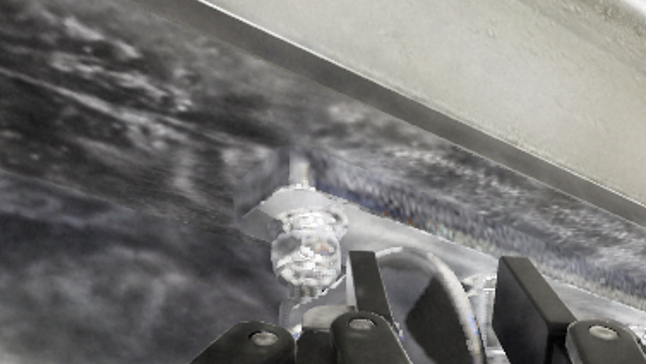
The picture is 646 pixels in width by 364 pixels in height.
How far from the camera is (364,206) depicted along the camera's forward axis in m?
0.24

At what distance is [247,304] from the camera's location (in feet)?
0.97

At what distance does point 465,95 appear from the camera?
0.25 meters

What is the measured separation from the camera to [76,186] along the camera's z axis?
266 mm

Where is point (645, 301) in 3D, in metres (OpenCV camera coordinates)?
(0.162, 0.060, 0.332)

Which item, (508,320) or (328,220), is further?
(328,220)

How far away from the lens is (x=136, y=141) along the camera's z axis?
0.24 m

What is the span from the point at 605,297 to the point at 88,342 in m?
0.24

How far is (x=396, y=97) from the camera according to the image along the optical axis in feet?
0.74

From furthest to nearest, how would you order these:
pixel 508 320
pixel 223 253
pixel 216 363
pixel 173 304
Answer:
pixel 223 253 → pixel 173 304 → pixel 508 320 → pixel 216 363

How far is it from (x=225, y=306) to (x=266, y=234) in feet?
0.16

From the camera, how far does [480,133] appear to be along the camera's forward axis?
246mm

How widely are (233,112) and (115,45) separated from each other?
0.05 metres

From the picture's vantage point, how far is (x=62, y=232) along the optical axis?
0.852ft

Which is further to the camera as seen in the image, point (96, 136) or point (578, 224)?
point (578, 224)

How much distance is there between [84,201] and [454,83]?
0.540 ft

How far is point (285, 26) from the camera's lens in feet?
0.68

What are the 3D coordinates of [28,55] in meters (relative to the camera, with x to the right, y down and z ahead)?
(-0.095, -0.040, 0.195)

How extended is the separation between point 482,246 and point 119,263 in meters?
0.16

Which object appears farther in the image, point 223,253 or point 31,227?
point 223,253

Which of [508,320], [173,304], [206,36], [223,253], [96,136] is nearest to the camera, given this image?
[508,320]

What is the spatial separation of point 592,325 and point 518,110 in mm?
156

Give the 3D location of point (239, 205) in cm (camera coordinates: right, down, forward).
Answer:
(-3.4, 0.9, 25.5)
